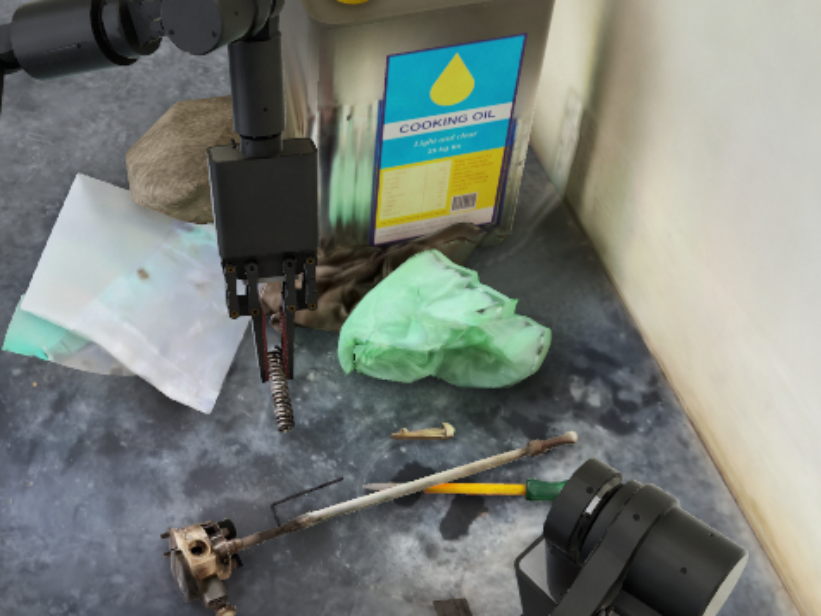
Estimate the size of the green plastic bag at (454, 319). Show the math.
Actual size: about 20.3 cm
Edge pixels: (353, 310), (549, 328)
Apparent size = sqrt((549 - 353)^2 + (328 - 310)^2) = 197 px
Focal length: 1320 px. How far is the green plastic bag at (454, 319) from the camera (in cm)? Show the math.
Depth = focal length * actual size / apparent size = 1320 * 20.3 / 197 = 136.0 cm
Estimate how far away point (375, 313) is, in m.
1.245
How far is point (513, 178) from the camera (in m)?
1.404
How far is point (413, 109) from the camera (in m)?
1.284
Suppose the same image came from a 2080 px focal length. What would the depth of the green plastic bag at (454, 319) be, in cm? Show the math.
Depth = focal length * actual size / apparent size = 2080 * 20.3 / 197 = 214.3 cm
